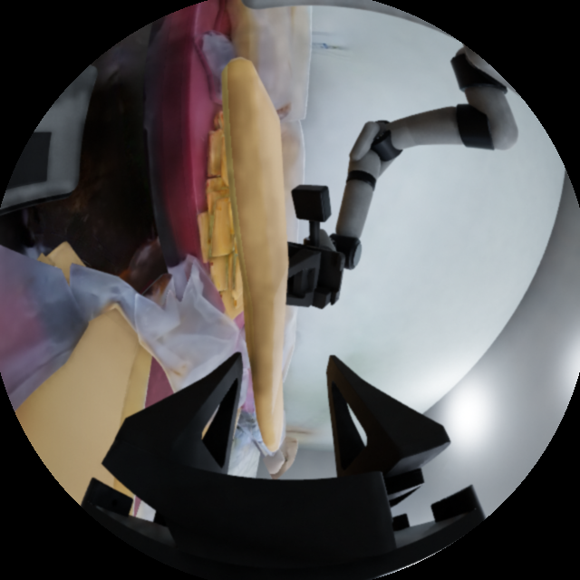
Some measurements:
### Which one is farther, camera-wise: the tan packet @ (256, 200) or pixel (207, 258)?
pixel (207, 258)

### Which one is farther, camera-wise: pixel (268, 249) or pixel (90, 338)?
pixel (90, 338)

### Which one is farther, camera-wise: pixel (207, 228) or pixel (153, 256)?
pixel (153, 256)

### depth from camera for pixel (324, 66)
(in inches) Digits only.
23.1

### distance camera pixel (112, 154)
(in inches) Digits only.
21.2

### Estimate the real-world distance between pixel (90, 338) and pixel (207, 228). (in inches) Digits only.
14.0

